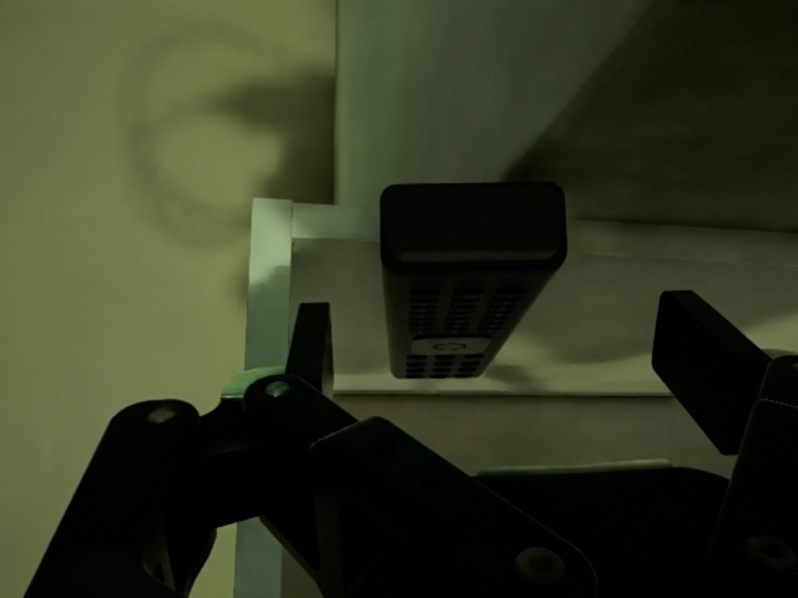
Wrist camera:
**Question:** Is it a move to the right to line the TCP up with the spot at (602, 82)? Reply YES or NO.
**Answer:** YES.

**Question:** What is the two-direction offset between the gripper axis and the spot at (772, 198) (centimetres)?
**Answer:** right: 10.7, up: 1.4

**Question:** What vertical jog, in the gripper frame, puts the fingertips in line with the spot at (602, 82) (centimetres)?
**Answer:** up: 5.7

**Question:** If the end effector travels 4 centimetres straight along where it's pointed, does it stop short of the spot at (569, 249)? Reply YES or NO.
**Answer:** YES.

